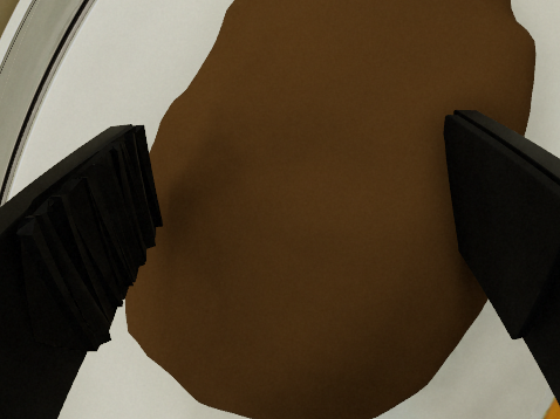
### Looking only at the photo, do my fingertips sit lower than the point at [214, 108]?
yes

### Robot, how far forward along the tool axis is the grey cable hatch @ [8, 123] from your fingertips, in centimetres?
15.5 cm

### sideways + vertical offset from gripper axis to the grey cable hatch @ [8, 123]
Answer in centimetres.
left by 24.4 cm, then down by 2.2 cm

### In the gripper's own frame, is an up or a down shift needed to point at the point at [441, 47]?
up

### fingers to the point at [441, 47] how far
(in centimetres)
5.2 cm

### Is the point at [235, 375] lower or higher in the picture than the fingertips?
lower

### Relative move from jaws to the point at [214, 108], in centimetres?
left by 2.3 cm, then up by 1.0 cm, then forward by 2.3 cm

